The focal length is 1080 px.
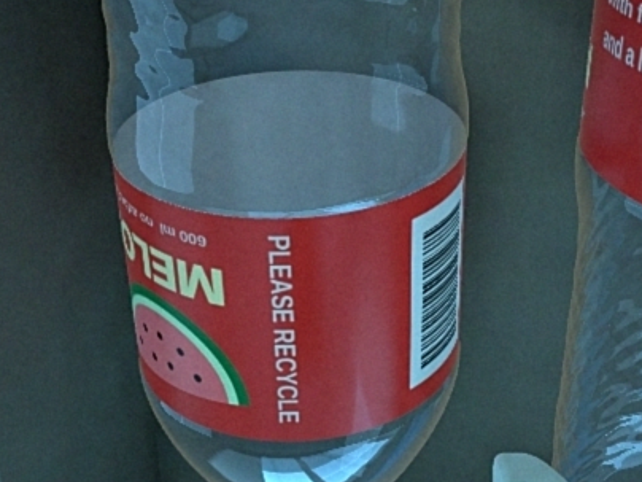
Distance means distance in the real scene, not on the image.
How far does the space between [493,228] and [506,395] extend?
0.145 ft

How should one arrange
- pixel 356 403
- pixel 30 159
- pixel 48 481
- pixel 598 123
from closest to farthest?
pixel 598 123
pixel 356 403
pixel 30 159
pixel 48 481

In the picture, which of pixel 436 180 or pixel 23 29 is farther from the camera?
pixel 23 29

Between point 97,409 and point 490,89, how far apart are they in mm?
117

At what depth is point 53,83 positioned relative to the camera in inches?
8.48

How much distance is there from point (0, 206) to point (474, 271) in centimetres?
10.1

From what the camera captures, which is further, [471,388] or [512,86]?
[471,388]

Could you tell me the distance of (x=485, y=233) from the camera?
233 millimetres

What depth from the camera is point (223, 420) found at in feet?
0.634

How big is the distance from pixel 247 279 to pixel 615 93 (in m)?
0.065

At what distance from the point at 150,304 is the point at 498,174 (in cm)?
7.9

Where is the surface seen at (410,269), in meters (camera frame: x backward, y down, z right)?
(-0.183, 0.005, 0.015)

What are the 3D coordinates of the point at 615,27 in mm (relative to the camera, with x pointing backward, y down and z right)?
(-156, -31, 43)

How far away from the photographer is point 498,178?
0.226 metres

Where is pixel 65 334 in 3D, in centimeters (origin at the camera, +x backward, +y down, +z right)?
(-23.4, 2.0, -5.5)

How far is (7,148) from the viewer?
0.202 metres

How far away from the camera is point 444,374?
20.4cm

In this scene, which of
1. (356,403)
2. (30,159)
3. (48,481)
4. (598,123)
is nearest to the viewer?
(598,123)

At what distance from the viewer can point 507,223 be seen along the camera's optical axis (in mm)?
230

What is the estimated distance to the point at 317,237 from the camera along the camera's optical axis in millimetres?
172

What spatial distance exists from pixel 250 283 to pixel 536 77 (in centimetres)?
7.6

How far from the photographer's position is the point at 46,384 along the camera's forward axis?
0.229 m

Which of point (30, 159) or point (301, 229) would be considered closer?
point (301, 229)
